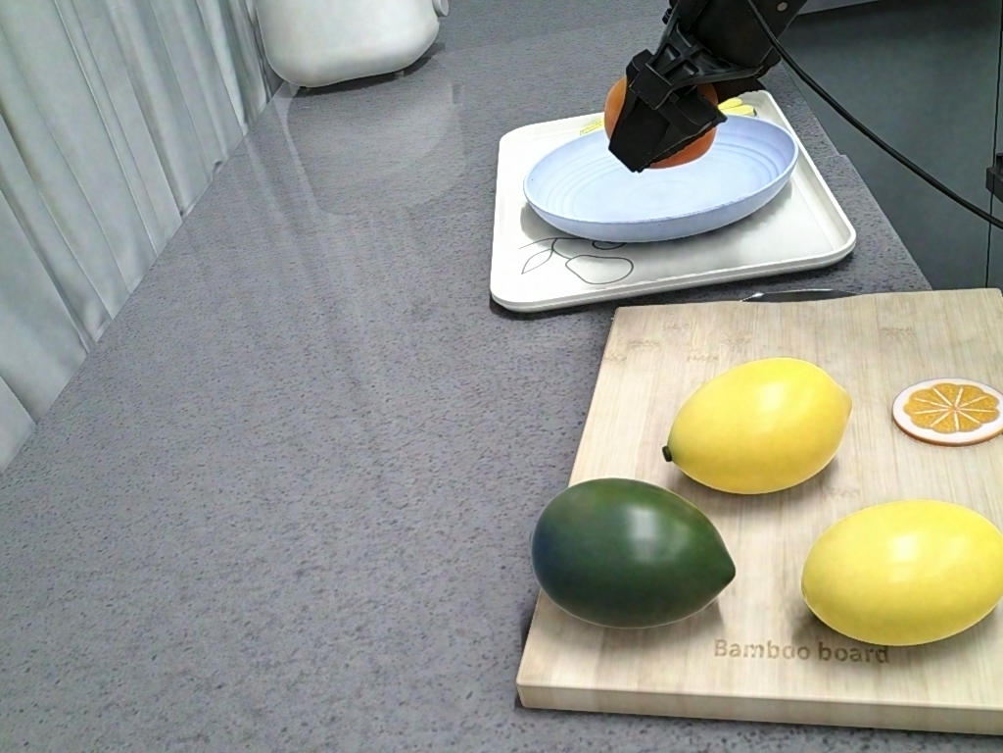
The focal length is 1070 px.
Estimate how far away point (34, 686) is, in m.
0.528
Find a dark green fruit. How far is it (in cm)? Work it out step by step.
Position in the image: (629, 563)
Opposite edges: (530, 552), (728, 552)
Apparent size = 728 - 530 = 198 px
Actual size: about 8.2 cm
Depth = focal length * actual size / apparent size = 1070 * 8.2 / 198 = 44.3 cm
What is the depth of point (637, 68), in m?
0.600
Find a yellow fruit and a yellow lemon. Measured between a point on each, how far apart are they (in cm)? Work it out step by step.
Yellow fruit: pixel (874, 586), depth: about 40.0 cm
Yellow lemon: pixel (747, 409), depth: about 48.8 cm
Gap across the image: about 6.9 cm
Depth gap = 48.8 - 40.0 = 8.8 cm
Straight-line distance = sqrt(gap across the image^2 + depth gap^2) = sqrt(6.9^2 + 8.8^2) = 11.2 cm
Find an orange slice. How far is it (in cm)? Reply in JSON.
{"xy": [971, 410], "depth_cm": 54.2}
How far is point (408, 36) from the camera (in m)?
1.311
